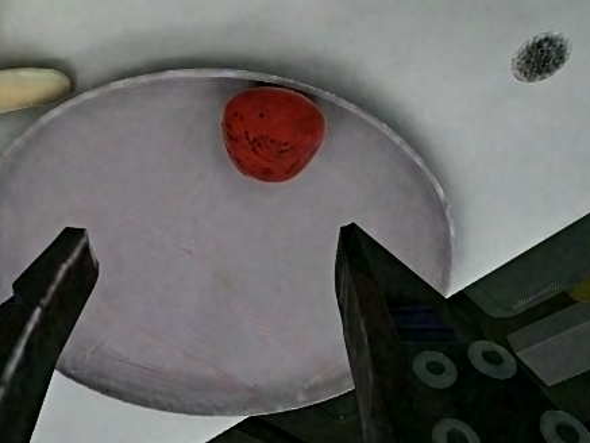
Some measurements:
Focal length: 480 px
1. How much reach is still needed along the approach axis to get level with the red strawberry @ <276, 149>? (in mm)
73 mm
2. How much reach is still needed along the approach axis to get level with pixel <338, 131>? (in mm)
112 mm
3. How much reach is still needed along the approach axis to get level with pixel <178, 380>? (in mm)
117 mm
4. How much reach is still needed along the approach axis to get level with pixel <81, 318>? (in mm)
114 mm
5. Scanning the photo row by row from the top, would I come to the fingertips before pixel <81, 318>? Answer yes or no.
yes
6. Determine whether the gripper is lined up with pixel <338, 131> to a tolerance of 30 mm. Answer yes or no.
no
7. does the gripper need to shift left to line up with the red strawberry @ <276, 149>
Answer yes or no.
no
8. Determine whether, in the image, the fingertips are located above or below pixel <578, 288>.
above
